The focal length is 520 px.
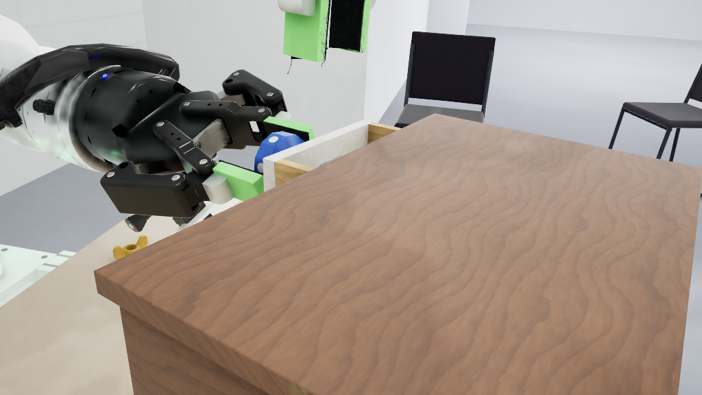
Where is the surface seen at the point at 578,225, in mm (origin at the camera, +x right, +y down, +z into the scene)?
(84, 10, 194)

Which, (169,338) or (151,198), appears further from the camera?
(151,198)

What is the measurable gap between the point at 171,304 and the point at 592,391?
105 millimetres

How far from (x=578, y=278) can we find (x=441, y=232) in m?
0.046

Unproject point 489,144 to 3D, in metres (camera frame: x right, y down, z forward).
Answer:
(0.073, -0.028, 0.277)

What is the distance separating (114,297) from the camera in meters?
0.149

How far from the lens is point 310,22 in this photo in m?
0.271

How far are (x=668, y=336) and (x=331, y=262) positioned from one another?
94 millimetres

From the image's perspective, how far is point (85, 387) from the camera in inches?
16.50

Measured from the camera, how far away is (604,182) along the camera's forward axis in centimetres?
23.5

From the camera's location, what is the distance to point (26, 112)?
39.9 cm

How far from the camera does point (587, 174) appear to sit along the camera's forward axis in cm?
24.3

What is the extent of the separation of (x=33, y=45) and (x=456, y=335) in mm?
424

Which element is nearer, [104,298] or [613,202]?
[613,202]

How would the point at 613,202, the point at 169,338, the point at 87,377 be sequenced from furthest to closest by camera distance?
the point at 87,377
the point at 613,202
the point at 169,338

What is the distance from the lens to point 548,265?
167mm

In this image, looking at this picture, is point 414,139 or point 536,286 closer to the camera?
point 536,286

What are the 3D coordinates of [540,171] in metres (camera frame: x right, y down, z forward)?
(0.088, -0.012, 0.244)

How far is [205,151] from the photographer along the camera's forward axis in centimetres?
35.5

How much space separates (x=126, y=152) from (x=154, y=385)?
0.223 meters

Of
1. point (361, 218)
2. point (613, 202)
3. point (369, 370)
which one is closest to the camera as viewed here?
point (369, 370)

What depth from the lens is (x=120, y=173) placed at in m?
0.327

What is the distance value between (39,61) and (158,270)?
11.54 inches
